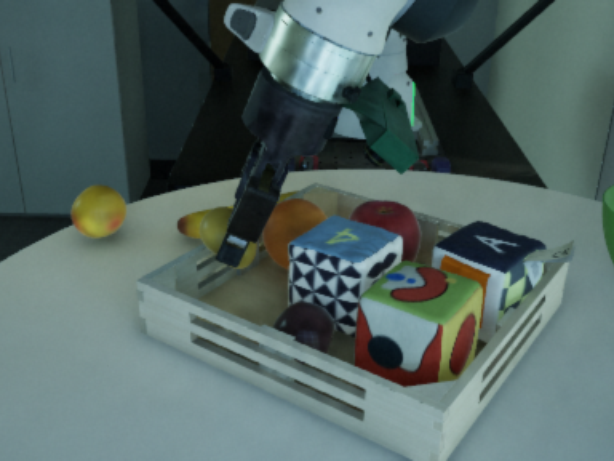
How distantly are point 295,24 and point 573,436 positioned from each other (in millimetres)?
381

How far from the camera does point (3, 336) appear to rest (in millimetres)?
679

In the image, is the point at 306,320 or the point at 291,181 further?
the point at 291,181

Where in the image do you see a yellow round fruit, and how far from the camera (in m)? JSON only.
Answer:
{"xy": [88, 208], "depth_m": 0.819}

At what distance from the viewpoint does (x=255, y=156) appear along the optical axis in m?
0.641

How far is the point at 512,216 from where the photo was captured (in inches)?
36.40

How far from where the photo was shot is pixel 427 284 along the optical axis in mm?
601

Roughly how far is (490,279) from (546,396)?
106 mm

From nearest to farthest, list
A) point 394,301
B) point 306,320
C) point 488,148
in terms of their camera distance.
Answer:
1. point 394,301
2. point 306,320
3. point 488,148

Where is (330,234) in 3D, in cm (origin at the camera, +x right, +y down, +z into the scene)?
(2.1, 0.4, 68.3)

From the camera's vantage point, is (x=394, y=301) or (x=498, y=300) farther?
(x=498, y=300)

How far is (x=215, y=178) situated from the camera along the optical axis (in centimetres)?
119.1

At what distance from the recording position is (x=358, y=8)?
1.820 feet

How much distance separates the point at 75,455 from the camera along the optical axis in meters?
0.548

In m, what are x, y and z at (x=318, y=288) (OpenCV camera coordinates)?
(0.011, 0.052, 0.661)

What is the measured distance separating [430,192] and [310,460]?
517 millimetres

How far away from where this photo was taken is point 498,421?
586 mm
